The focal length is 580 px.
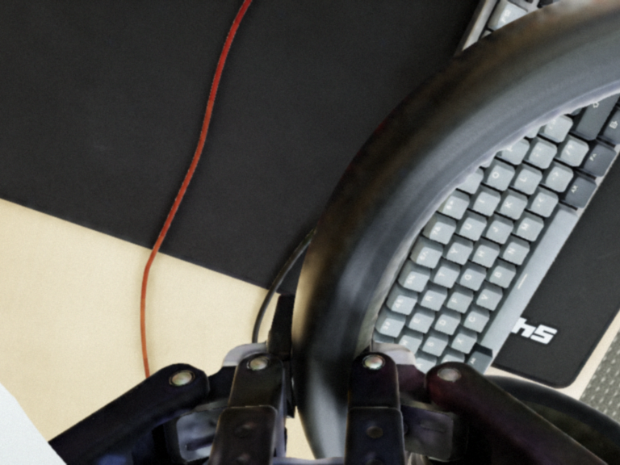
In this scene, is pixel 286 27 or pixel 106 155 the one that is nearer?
pixel 286 27

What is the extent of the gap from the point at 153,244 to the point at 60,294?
81 millimetres

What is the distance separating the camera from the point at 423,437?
14.3 centimetres

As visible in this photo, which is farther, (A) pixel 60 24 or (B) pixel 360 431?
(A) pixel 60 24

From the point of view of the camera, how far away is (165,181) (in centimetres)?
40.0

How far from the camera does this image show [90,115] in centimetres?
38.5

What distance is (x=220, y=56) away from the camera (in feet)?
1.21

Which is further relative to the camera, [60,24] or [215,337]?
[215,337]

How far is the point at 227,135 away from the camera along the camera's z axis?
38.9cm

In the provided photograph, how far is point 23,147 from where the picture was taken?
1.286ft

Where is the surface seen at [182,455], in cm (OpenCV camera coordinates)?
(-3.1, 5.5, 14.6)

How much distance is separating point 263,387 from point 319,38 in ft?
0.91

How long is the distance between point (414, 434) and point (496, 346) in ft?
0.96

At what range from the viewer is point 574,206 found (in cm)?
38.3

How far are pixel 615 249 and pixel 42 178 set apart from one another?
40.9cm

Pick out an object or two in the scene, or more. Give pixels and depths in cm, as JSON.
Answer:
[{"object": "keyboard cable", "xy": [295, 253], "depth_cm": 41.2}, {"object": "red mouse cable", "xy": [152, 254], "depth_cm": 41.3}]

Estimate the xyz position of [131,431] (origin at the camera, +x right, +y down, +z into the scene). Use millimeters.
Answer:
(-39, 44, 130)

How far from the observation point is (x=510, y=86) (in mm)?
121
